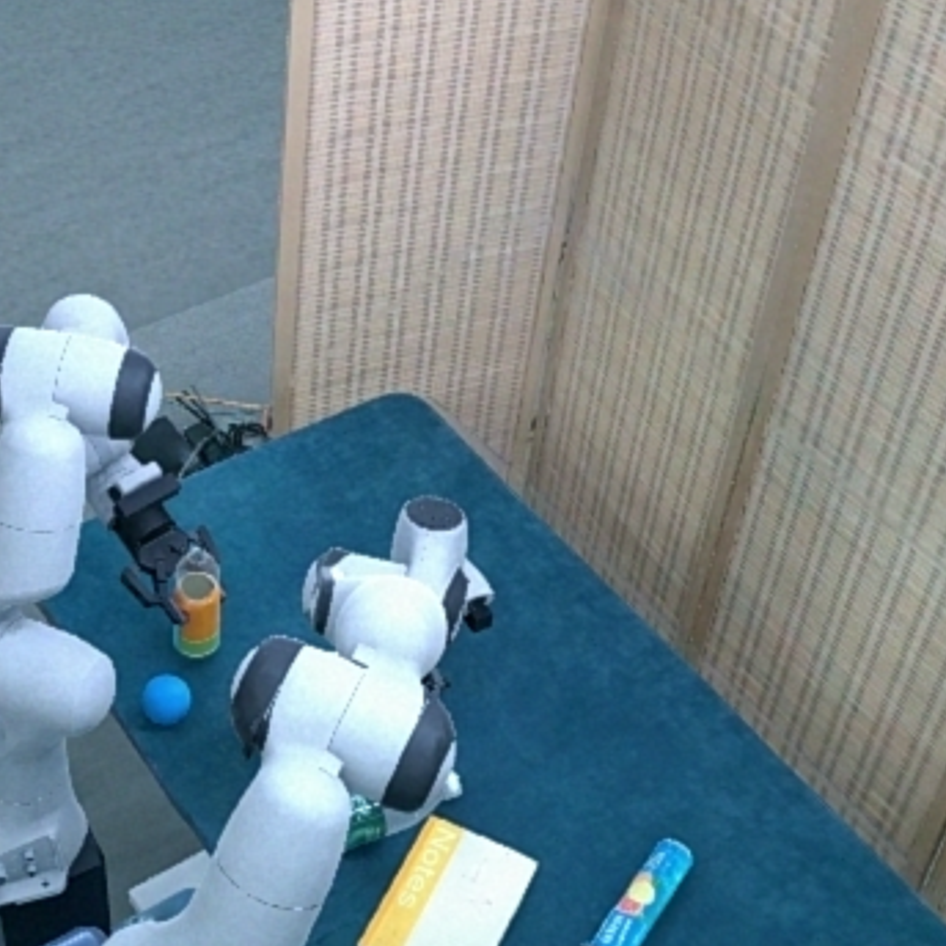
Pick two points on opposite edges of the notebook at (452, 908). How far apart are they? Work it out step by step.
Real span ≈ 14.5 cm
Endpoints: (394, 880), (503, 934)
Span in pixels = √((503 − 394)² + (934 − 880)²) = 122 px
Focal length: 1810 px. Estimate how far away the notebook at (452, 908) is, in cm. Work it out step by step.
Distance = focal length × real span / span in pixels = 1810 × 14.5 / 122 = 215.1 cm
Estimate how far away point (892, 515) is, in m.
2.448
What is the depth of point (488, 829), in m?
2.286
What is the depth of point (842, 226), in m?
2.347
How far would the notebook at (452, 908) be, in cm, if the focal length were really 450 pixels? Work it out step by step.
Distance = focal length × real span / span in pixels = 450 × 14.5 / 122 = 53.5 cm
